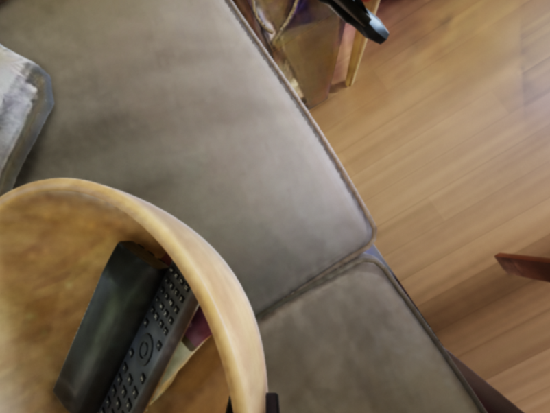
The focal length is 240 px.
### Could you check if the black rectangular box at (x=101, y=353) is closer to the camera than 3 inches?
No

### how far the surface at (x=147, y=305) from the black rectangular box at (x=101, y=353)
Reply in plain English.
My estimate is 2.1 inches.

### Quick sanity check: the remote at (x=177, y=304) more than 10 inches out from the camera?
No

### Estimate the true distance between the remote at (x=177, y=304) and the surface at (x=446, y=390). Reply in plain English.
They're about 11.1 inches apart.

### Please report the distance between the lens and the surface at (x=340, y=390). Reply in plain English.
Roughly 9.5 inches from the viewpoint.

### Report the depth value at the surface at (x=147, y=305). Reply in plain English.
I'd say 7.7 inches.

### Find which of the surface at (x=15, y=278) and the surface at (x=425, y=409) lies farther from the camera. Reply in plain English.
The surface at (x=425, y=409), it's more distant.

